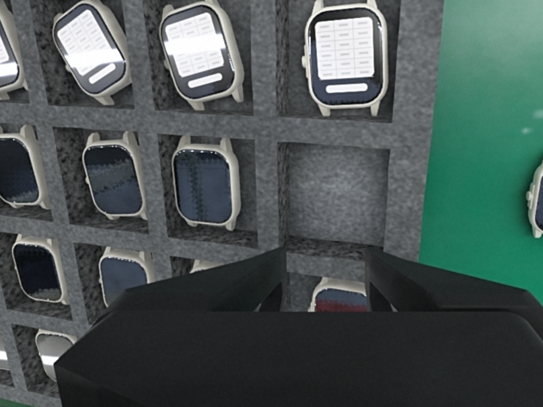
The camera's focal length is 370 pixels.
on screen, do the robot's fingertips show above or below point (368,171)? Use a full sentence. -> In the picture, the robot's fingertips are below point (368,171).
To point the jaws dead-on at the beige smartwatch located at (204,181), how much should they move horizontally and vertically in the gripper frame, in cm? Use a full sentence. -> The move is 6.8 cm to the left and 1.0 cm up.
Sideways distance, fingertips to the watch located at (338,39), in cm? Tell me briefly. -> My estimate is 0.6 cm to the right.
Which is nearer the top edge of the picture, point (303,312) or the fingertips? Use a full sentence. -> The fingertips are nearer the top of the picture than point (303,312).
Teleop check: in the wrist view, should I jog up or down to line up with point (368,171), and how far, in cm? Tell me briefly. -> Should be 1.7 cm up.
